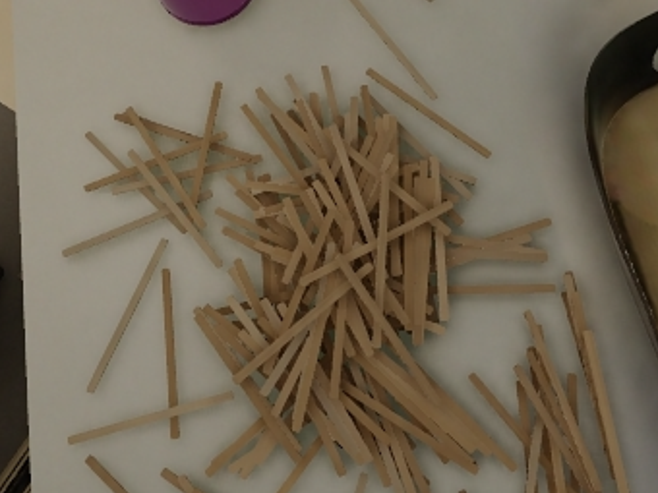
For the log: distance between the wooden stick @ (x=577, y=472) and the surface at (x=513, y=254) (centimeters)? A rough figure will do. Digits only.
13
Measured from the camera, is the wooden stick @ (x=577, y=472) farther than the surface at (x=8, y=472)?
Nope.
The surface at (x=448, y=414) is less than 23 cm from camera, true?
Nope.
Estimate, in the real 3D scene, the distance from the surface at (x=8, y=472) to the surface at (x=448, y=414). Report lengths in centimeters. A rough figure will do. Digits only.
68
